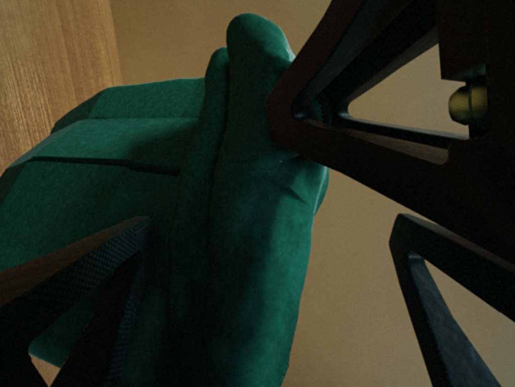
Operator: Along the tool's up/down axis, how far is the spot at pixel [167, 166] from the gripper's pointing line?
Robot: Up: 0.9 centimeters.
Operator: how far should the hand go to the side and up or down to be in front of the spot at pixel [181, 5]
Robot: Left: 10.9 centimeters and up: 7.0 centimeters.
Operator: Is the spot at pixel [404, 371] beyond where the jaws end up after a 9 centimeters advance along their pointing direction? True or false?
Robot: True.
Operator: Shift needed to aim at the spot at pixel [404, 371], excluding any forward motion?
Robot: Right: 19.5 centimeters and down: 35.4 centimeters.
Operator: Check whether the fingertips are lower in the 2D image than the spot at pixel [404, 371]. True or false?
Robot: False.
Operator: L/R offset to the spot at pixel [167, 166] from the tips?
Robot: Left: 4.7 centimeters.
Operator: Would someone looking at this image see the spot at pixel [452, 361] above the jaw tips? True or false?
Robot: False.
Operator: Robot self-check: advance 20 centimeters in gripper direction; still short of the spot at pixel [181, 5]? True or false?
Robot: True.
